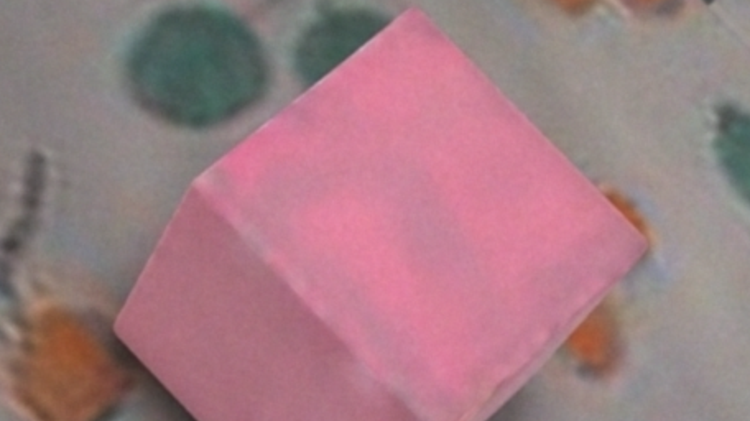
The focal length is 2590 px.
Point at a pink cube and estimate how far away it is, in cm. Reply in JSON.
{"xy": [415, 178], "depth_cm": 52.0}
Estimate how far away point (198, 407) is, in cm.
55.1
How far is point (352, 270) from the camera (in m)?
0.505
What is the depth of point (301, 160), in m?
0.514
